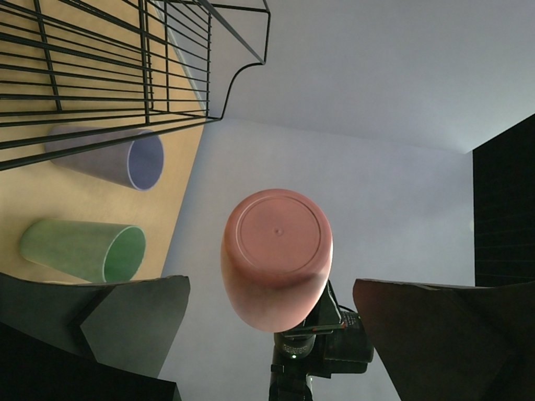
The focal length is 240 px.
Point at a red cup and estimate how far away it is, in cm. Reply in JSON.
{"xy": [278, 287], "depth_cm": 10.3}
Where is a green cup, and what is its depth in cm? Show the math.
Position in the image: (78, 249)
Opposite edges: (79, 278), (84, 220)
Apparent span = √((84 − 79)² + (278 − 220)²) = 58 px
Actual span ≈ 7.6 cm
Distance from the camera = focal length × actual span ÷ apparent span = 240 × 7.6 ÷ 58 = 31.4 cm
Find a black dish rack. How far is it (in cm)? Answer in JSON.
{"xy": [68, 151], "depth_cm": 17.0}
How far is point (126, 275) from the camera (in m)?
0.35
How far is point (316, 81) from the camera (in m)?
0.64
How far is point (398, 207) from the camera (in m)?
0.79
